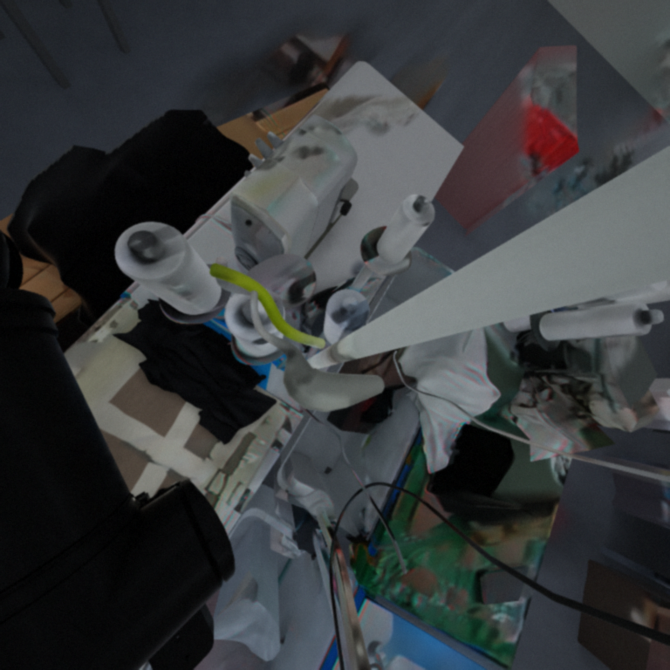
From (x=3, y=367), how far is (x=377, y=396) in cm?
81.8

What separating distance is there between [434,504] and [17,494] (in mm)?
790

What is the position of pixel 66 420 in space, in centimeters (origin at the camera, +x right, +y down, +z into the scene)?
(-15.5, 5.0, 13.8)

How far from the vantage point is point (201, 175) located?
835 mm

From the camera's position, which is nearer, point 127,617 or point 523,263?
point 523,263

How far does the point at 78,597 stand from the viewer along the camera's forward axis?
11.9cm

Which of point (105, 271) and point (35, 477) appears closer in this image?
point (35, 477)

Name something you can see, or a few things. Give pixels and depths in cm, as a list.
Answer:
- black garment (219,393): 55.5 cm
- white thread stand (575,260): 4.0 cm
- white thread cone (164,257): 28.5 cm
- yellow-green curved tube (218,270): 17.5 cm

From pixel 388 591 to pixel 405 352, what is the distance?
0.63 m

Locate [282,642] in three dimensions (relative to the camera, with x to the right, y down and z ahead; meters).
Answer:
(-0.151, 0.882, 0.683)

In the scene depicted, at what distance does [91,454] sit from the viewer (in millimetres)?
143

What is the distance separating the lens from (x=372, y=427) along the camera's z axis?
846 mm

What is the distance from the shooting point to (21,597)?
10.9cm

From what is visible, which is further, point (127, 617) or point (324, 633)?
point (324, 633)

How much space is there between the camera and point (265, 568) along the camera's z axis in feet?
2.25

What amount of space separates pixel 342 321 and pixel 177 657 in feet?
1.31

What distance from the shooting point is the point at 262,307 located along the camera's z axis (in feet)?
0.90

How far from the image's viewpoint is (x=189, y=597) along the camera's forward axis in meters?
0.14
